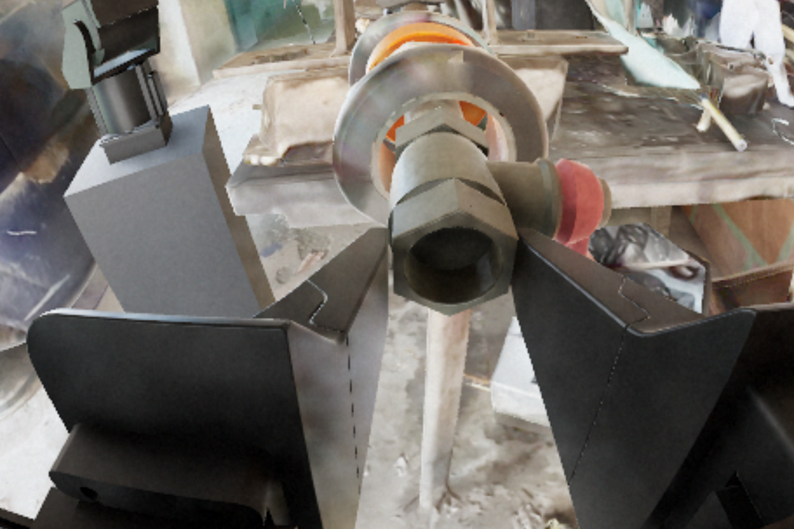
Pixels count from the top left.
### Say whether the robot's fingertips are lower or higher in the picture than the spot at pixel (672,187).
Lower.

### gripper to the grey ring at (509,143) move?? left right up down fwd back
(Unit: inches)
1.2 in to the right; 0.3 in up; 2.5 in forward.

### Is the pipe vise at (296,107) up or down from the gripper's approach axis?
Down.

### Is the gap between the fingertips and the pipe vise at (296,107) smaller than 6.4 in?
No.

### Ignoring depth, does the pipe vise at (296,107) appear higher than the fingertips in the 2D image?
Yes.

